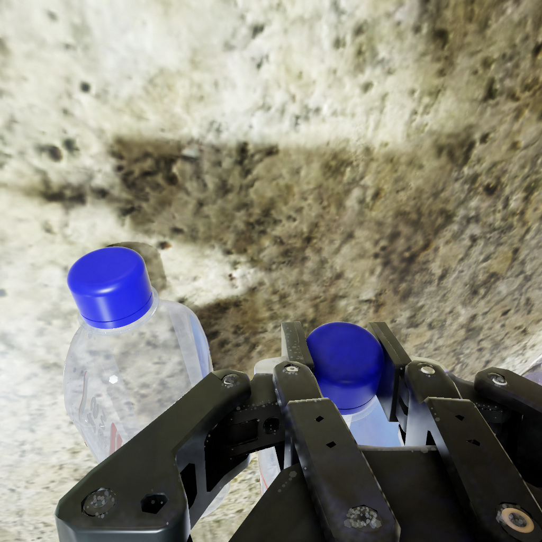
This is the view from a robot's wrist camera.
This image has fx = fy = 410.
What's the camera's distance to the spot at pixel (324, 393), in mm? Reply in plain English.
141 mm from the camera.
Please determine how far apart the spot at pixel (377, 0) and the spot at pixel (324, 393) are. In mm, please. Reply in plain English.
About 151 mm apart.
If I drew a straight line from the spot at pixel (334, 146) to the spot at pixel (81, 5), how long would it be, in mm? Reply in plain English.
roughly 112 mm
How far is the spot at pixel (18, 250) to the spot at pixel (66, 489), in mm? Reply in plain English.
roughly 203 mm
How far does the spot at pixel (18, 250) lie from the point of view of this shot, in mm? Reply in plain English.
175 mm.
I wonder if the spot at pixel (81, 5) is further away from the camera than the spot at pixel (376, 3).
No.
Work out which of the spot at pixel (66, 489) and the spot at pixel (377, 0) is closer to the camera. Reply in plain English.
The spot at pixel (377, 0) is nearer the lens.
